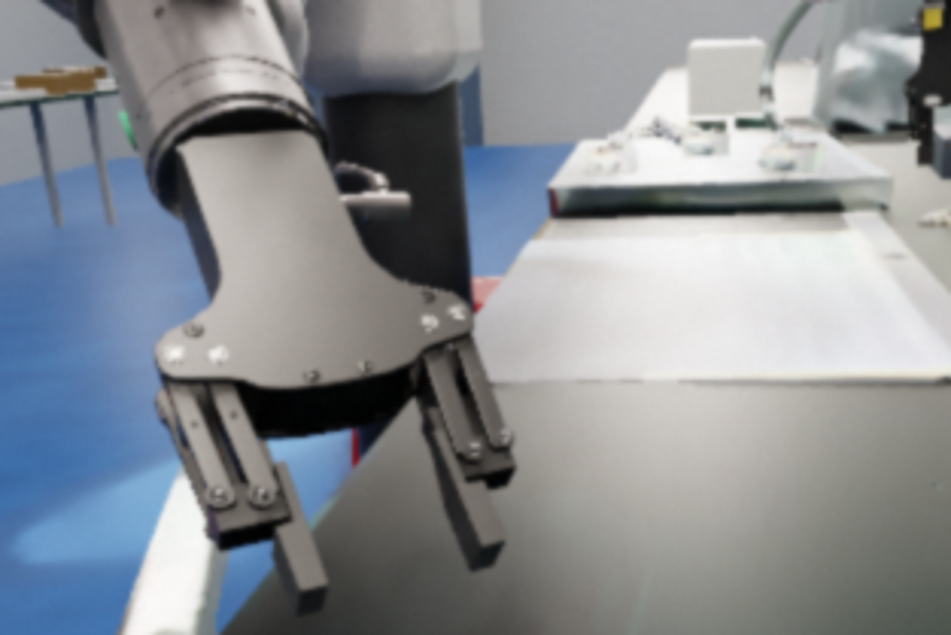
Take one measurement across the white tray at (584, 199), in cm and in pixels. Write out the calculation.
Physical size: about 35.5 cm
Edge pixels: (553, 179), (883, 171)
Apparent size = sqrt((883 - 553)^2 + (179 - 171)^2) = 330 px
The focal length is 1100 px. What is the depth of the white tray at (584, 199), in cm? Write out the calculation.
Distance from the camera = focal length * physical size / apparent size = 1100 * 35.5 / 330 = 118.3 cm
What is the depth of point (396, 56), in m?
0.93
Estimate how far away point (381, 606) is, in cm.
40.7
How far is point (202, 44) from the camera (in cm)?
34.0
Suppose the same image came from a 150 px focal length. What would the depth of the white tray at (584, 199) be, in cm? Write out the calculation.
Distance from the camera = focal length * physical size / apparent size = 150 * 35.5 / 330 = 16.1 cm
